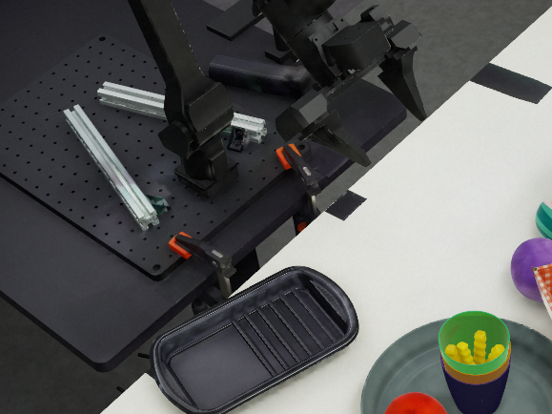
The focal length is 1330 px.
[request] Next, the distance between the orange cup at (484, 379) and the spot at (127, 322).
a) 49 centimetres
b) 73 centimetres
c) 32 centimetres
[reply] a
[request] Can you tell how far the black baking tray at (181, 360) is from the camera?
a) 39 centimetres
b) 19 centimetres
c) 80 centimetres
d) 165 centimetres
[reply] d
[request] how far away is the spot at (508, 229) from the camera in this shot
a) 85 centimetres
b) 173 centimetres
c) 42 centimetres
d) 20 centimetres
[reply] b
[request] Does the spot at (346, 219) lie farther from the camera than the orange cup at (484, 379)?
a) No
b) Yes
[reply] b
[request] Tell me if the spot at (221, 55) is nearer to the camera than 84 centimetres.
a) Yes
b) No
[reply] b
